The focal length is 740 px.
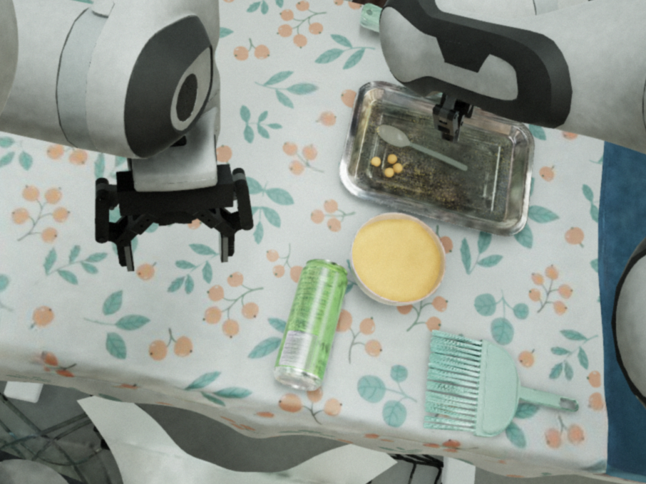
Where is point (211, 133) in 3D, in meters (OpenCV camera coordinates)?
(-0.087, -0.085, 0.576)

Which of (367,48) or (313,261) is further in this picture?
(367,48)

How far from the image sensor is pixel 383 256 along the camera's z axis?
897mm

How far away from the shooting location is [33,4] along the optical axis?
0.47 m

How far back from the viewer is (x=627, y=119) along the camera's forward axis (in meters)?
0.43

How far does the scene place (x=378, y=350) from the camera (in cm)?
88.8

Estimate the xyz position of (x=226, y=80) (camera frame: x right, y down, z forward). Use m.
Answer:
(-0.131, -0.219, 0.997)

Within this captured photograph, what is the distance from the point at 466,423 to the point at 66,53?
62.1 cm

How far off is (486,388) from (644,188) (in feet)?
1.31

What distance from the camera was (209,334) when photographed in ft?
2.82

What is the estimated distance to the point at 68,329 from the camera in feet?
2.72

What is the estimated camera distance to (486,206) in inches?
39.02

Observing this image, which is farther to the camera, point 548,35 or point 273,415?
point 273,415

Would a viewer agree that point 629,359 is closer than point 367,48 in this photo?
Yes

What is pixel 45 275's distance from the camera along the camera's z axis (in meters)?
0.85

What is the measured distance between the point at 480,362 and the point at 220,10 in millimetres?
598

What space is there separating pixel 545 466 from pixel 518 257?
263 millimetres
